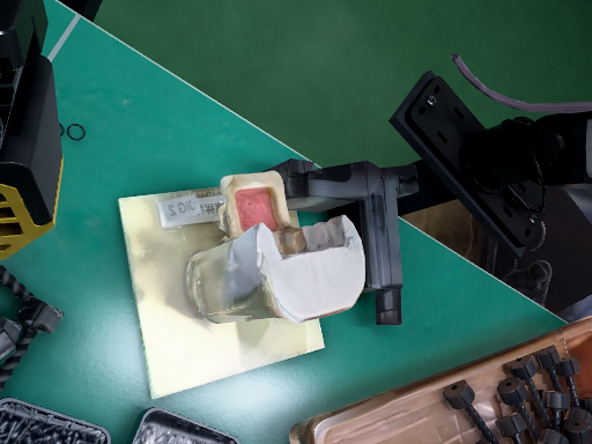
### At what distance from the camera does the point at (74, 80) appear? Use cm. Reply in plain English.
The point at (74, 80) sits about 45.7 cm away.

### Quick one: depth of the black rod at (510, 389)? Use cm. Reply in plain English.
That's 58.9 cm.

### How far off is the black rod at (510, 389) from the point at (479, 93)? Use cm. Reply in plain English.
I'd say 135.5 cm.

### Tell me whether the point at (189, 189) is closer to the camera than the point at (471, 286). Reply YES or NO.
YES.

### The point at (479, 93) is less than 260 cm from camera, true? Reply YES or NO.
YES.

